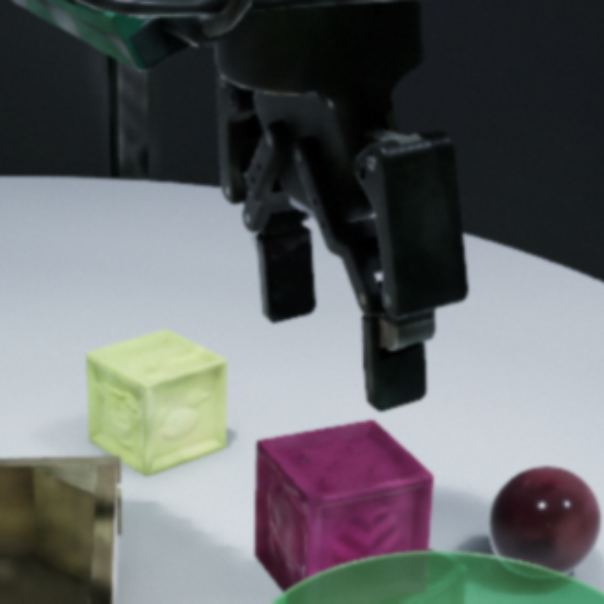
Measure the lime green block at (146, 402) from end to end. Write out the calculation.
Real span ~ 7.4 cm
Endpoints: (88, 402), (225, 402)
Span in pixels = 225 - 88 = 137 px
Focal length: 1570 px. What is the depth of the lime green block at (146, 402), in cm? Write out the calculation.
Depth = focal length * real span / span in pixels = 1570 * 7.4 / 137 = 84.8 cm
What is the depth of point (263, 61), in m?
0.528
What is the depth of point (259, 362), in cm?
96.5
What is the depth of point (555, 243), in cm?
159.6
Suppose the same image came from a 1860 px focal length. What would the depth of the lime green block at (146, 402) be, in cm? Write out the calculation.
Depth = focal length * real span / span in pixels = 1860 * 7.4 / 137 = 100.5 cm
